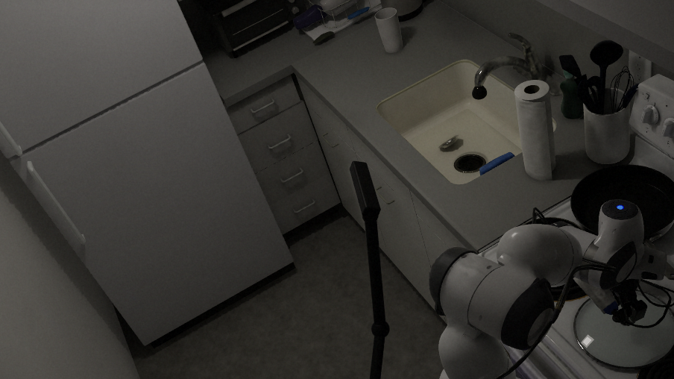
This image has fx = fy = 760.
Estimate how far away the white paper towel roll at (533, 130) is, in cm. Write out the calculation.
True size ~ 9.1 cm
Edge pixels: (519, 132), (553, 129)
Apparent size = sqrt((553 - 519)**2 + (132 - 129)**2) = 34 px
Distance = focal length * true size / apparent size = 760 * 9.1 / 34 = 203.4 cm
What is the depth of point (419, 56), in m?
2.827
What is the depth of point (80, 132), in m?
2.645
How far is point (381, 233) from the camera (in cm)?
317.4
